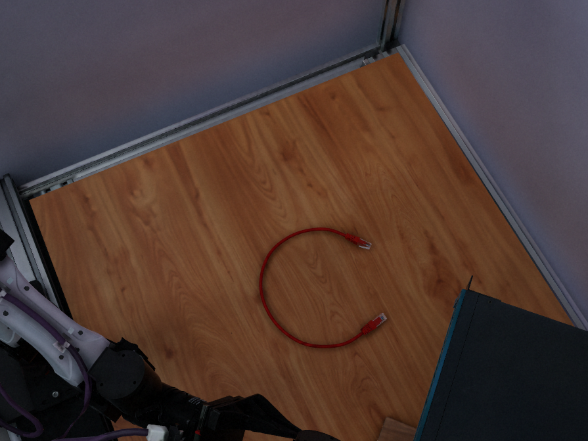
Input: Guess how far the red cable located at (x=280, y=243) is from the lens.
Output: It's 4.3 feet away.
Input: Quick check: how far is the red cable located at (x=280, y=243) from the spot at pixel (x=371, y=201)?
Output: Somewhere around 0.6 feet.
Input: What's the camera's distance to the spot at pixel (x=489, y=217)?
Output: Approximately 4.4 feet.
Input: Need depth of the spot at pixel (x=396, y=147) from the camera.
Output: Somewhere near 4.6 feet.
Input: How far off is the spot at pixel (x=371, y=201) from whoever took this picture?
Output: 4.4 feet or so.
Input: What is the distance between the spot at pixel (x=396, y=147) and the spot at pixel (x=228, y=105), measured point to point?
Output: Looks like 1.1 feet.
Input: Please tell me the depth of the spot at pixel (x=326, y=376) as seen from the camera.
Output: I'd estimate 4.0 feet.
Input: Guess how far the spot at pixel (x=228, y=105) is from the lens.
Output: Its depth is about 4.9 feet.
